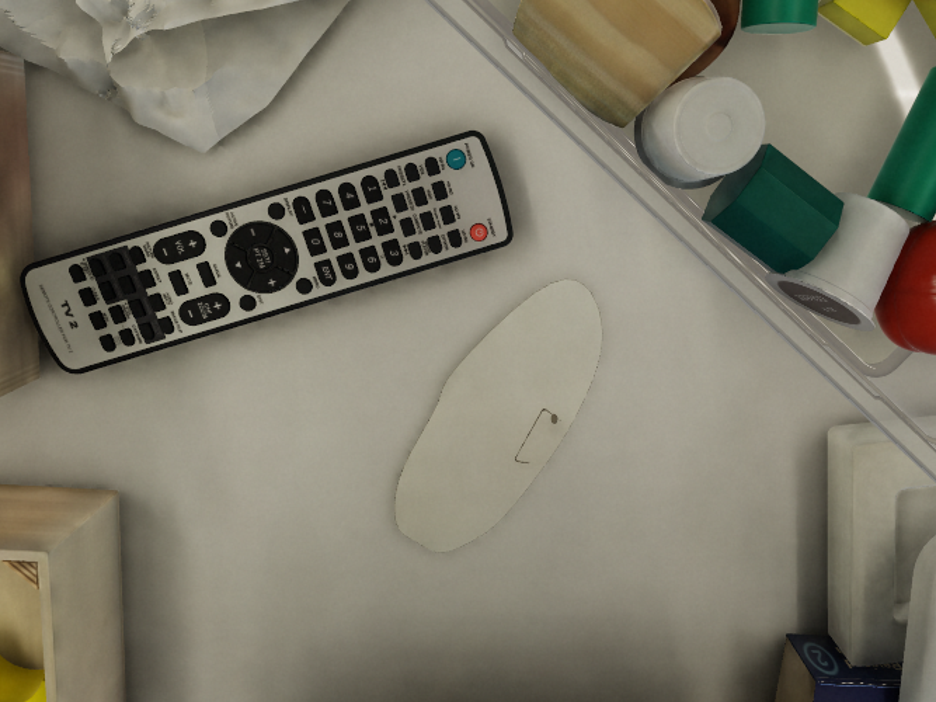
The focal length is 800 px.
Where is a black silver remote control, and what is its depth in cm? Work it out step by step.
Position in the image: (434, 197)
Opposite edges: (33, 325), (502, 184)
Size in the image = √((502 − 33)² + (325 − 184)²) = 490 px
Physical size ≈ 20.6 cm
Distance from the camera = focal length × physical size ÷ size in the image = 800 × 20.6 ÷ 490 = 33.6 cm
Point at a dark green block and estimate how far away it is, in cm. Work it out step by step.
Position in the image: (793, 233)
Opposite edges: (743, 251), (805, 171)
Size in the image = √((805 − 743)² + (251 − 171)²) = 101 px
Physical size ≈ 4.0 cm
Distance from the camera = focal length × physical size ÷ size in the image = 800 × 4.0 ÷ 101 = 31.7 cm
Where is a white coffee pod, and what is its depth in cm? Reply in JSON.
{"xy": [714, 120], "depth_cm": 30.8}
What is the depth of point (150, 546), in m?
0.386
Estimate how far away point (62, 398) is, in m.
0.367
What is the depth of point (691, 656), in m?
0.418
